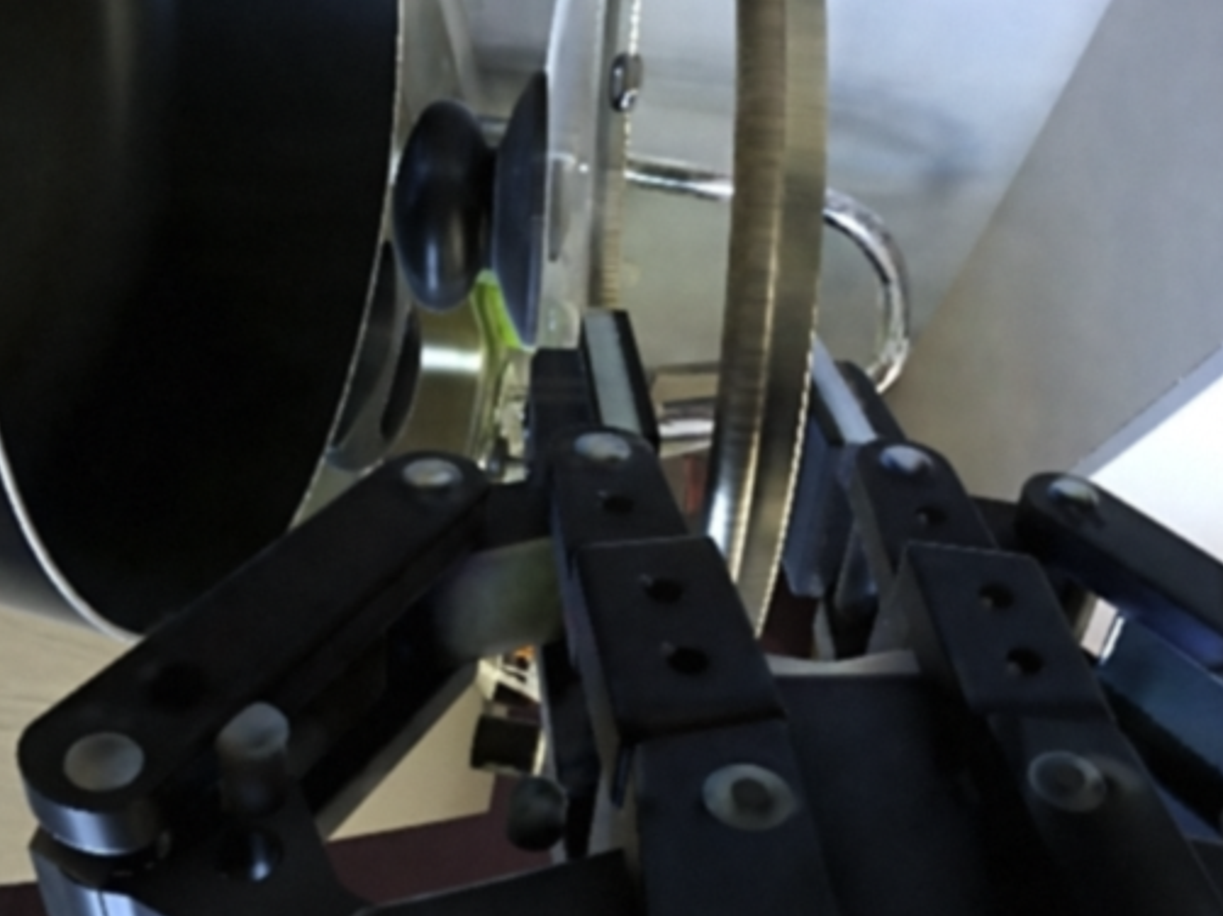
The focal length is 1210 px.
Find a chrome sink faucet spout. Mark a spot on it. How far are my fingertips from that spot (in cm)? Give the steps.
Where the fingertips would meet: at (685, 381), depth ~ 17.3 cm
Chrome sink faucet spout: at (880, 252), depth ~ 87.5 cm
Forward = object depth - fingertip depth = 87.5 - 17.3 = 70.2 cm
Right of the fingertips ~ 29.0 cm
Down from the fingertips ~ -11.2 cm
Total distance = sqrt(forward**2 + right**2 + down**2) = sqrt(70.2**2 + 29.0**2 + (-11.2)**2) = 76.8 cm
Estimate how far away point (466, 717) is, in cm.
154.8
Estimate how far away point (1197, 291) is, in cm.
59.0
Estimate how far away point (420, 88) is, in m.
0.860
